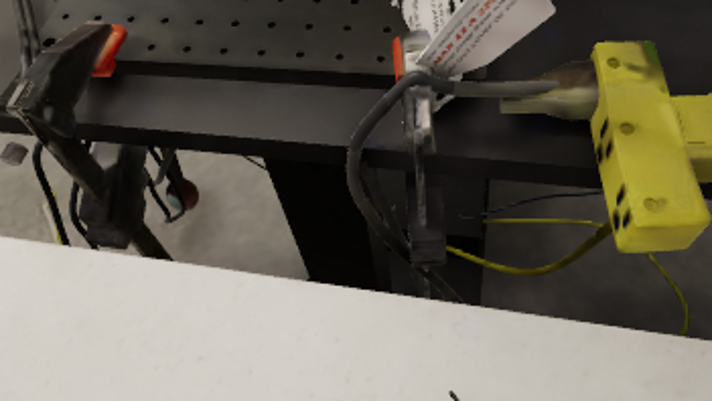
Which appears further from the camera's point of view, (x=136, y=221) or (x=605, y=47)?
(x=136, y=221)

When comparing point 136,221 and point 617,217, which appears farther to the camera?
point 136,221

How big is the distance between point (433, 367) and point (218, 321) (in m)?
0.109

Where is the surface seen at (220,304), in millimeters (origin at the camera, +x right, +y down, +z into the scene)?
(-70, 54, 304)

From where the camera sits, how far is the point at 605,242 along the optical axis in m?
1.243

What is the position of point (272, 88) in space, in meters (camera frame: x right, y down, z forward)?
(-0.052, -0.070, 0.368)

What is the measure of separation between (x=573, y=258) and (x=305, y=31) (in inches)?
16.60

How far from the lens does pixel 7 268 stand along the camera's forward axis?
1.084 feet

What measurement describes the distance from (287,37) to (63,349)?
21.9 cm

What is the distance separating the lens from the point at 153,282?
316mm

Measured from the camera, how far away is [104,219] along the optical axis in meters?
0.388

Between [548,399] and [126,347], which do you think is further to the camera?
[126,347]

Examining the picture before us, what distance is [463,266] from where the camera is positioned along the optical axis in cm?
114.3

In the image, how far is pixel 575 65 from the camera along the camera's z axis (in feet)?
1.025

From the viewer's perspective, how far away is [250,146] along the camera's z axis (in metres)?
0.356

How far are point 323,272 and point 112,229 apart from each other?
0.302 metres

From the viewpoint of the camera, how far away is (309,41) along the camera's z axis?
0.369 meters

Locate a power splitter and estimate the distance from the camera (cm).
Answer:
(664, 199), 26.7 cm
